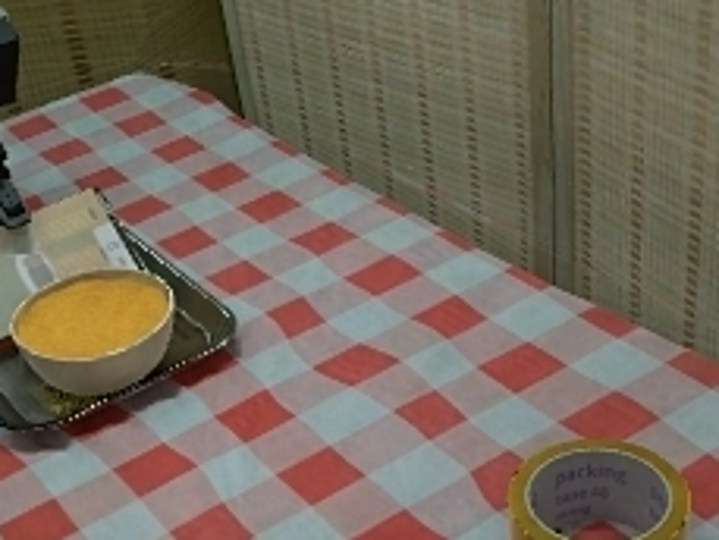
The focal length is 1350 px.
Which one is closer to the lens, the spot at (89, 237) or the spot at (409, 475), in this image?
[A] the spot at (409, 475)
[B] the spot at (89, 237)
[A] the spot at (409, 475)
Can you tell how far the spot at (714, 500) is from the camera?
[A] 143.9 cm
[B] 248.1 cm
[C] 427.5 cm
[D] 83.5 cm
[D] 83.5 cm
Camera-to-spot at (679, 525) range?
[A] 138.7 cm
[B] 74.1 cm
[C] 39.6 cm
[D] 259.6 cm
[B] 74.1 cm
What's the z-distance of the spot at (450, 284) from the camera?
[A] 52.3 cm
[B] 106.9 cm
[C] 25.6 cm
[B] 106.9 cm
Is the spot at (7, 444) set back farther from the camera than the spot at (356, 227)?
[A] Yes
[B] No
[B] No
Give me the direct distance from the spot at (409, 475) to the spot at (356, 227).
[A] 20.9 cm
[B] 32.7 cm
[B] 32.7 cm
